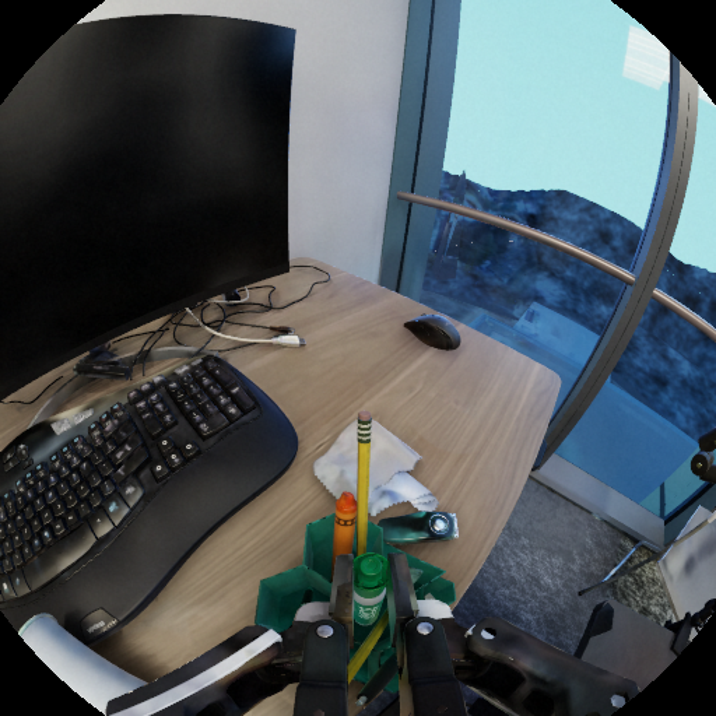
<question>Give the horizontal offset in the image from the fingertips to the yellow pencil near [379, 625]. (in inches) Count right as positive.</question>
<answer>0.4</answer>
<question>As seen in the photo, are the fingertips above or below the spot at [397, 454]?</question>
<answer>below</answer>
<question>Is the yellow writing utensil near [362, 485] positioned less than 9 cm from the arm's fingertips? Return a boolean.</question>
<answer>true</answer>
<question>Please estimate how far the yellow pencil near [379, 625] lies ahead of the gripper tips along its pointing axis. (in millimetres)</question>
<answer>40</answer>
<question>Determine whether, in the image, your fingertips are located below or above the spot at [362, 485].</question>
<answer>below</answer>
